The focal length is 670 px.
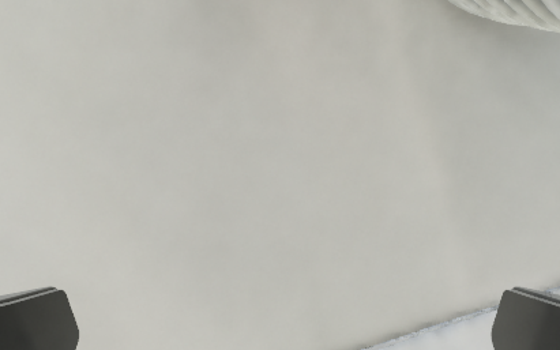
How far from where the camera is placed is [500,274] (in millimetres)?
248

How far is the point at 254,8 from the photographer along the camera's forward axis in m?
0.194

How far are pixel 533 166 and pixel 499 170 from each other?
0.014m

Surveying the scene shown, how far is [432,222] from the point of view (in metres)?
0.233

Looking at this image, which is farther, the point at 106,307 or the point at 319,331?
the point at 319,331

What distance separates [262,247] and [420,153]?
0.202ft

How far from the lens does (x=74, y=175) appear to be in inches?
7.65

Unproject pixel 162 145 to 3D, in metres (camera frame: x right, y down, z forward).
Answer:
(-0.034, -0.009, 0.199)

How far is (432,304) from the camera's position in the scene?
24.4 centimetres

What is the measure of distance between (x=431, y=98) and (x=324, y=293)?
0.246 feet

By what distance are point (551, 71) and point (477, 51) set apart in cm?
3.0

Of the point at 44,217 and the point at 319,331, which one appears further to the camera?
the point at 319,331

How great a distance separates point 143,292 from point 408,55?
0.112 meters

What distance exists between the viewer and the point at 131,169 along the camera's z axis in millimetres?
198

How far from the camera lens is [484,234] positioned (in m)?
0.240

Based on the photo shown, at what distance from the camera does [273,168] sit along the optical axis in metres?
0.210

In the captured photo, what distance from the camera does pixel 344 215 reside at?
0.222 metres

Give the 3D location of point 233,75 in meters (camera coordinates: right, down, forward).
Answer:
(-0.013, -0.029, 0.198)

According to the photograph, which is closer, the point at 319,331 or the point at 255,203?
the point at 255,203

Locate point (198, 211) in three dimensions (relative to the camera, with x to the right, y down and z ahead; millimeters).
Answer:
(-25, 12, 208)

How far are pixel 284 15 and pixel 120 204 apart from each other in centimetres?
7.4
